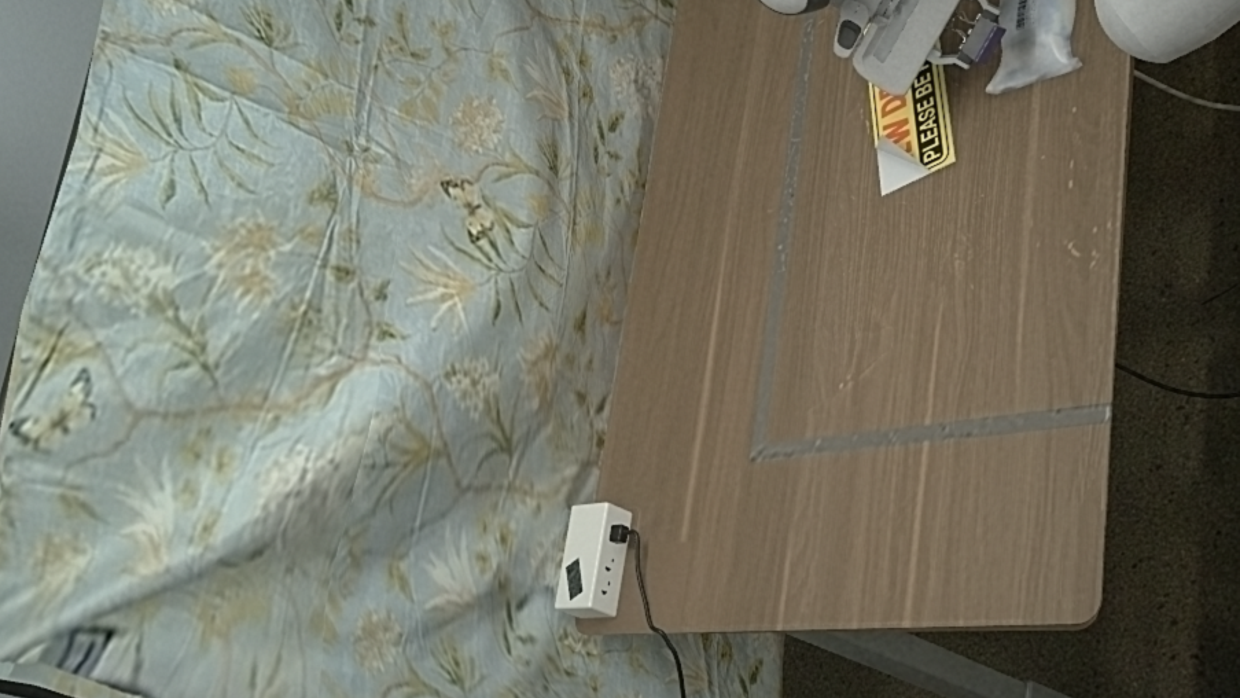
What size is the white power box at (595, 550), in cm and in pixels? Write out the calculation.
Real span ≈ 14.8 cm
Edge pixels: (584, 618), (603, 503)
Apparent span = sqrt((603 - 584)^2 + (618 - 503)^2) = 117 px
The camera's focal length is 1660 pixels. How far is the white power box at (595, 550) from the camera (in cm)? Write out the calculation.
Distance from the camera = focal length * real span / apparent span = 1660 * 14.8 / 117 = 210.0 cm
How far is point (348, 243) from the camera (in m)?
1.932
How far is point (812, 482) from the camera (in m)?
1.937
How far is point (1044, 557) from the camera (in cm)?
167.6
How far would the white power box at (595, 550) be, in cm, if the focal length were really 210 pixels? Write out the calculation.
Distance from the camera = focal length * real span / apparent span = 210 * 14.8 / 117 = 26.6 cm
